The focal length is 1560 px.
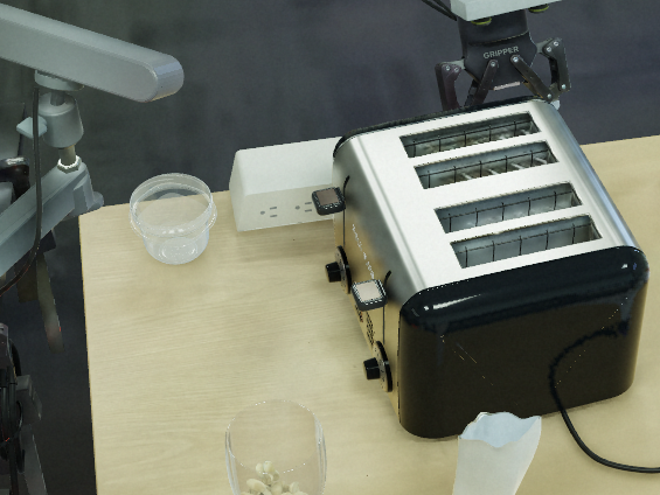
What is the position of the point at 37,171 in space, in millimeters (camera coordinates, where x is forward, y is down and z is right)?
(1069, -51, -197)

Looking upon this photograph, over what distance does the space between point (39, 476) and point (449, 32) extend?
1826 mm

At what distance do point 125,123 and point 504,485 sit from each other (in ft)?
6.329

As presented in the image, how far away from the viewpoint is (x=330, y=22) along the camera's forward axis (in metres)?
3.304

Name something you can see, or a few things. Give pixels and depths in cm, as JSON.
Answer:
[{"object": "clear plastic bowl", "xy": [182, 228], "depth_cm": 163.6}, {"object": "clear wine glass", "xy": [271, 425], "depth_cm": 129.5}]

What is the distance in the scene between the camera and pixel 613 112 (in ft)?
10.009

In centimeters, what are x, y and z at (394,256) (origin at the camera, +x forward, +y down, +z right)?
(143.2, 0.8, 5.9)

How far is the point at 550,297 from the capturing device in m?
1.401

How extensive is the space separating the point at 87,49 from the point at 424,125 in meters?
0.575

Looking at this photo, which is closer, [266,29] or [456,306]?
[456,306]

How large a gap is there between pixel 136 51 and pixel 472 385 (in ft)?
1.770

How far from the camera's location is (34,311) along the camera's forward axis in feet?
8.895

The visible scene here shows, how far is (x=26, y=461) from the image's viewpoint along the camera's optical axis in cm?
165.4

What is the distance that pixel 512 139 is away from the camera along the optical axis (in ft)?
5.045

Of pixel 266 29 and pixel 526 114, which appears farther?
pixel 266 29

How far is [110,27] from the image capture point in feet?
10.888

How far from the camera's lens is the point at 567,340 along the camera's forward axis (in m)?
1.439

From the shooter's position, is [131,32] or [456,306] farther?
[131,32]
